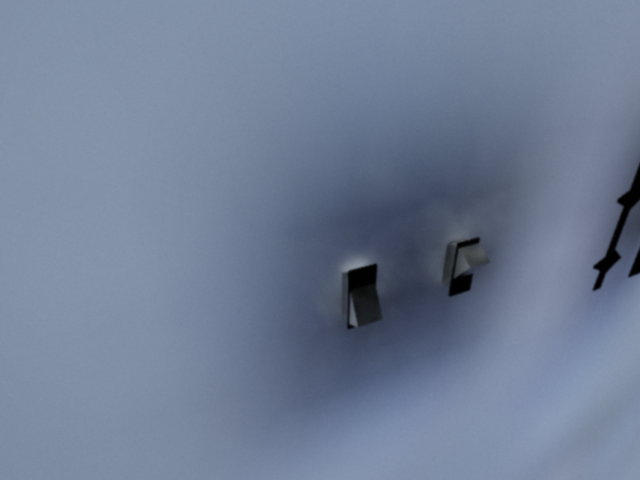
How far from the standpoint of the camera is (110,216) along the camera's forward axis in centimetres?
9.1

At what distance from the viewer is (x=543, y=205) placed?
16.0 cm

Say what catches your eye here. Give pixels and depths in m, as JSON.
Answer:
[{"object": "light switch toggle", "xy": [358, 314], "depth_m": 0.126}]

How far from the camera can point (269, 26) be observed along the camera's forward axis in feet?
0.291

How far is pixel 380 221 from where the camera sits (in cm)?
12.7

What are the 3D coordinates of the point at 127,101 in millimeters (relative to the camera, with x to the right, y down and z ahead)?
(-43, -31, 83)

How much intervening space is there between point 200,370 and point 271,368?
0.081 ft

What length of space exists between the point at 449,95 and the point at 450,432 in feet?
0.599

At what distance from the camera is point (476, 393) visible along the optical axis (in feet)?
0.666

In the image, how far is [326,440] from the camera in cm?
16.4

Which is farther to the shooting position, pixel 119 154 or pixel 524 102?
pixel 524 102

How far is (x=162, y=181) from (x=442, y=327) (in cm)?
13.0

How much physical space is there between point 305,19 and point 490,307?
0.479ft

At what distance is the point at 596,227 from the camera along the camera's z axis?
0.607 ft

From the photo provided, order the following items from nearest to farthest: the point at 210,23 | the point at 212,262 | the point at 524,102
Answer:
the point at 210,23
the point at 212,262
the point at 524,102

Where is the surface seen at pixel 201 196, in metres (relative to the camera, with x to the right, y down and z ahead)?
(-0.031, -0.011, 0.098)

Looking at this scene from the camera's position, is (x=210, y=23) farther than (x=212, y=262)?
No

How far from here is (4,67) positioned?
0.239 ft
